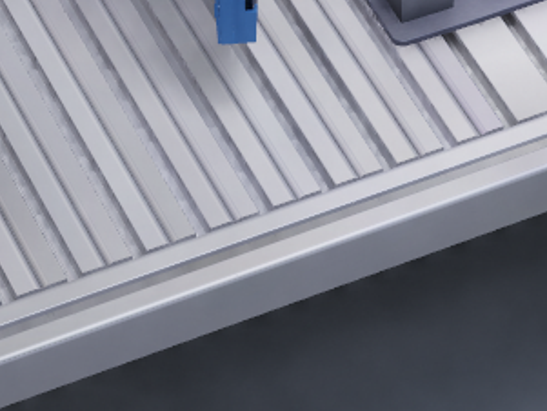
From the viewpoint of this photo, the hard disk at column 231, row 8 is 1.91 m away.
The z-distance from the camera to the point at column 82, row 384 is 2.49 m.
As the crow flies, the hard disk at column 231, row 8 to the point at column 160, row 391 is 0.64 m.
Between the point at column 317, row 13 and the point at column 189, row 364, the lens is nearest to the point at column 317, row 13.
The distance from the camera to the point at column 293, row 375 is 2.50 m.
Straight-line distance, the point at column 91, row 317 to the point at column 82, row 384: 0.62 m.
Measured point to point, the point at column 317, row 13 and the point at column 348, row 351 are 0.53 m apart.
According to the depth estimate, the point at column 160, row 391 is 2.49 m from the camera.
